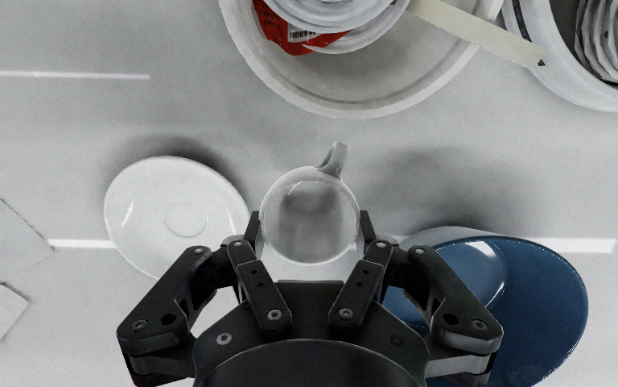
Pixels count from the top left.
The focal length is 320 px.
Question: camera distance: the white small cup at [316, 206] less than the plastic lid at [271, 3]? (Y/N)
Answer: N

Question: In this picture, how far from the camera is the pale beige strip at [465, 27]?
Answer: 17.5 cm

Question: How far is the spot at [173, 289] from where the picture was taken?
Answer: 13.5 cm

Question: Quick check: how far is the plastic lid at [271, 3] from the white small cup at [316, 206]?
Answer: 13.4 cm

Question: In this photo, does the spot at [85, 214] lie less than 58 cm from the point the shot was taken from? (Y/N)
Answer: Y

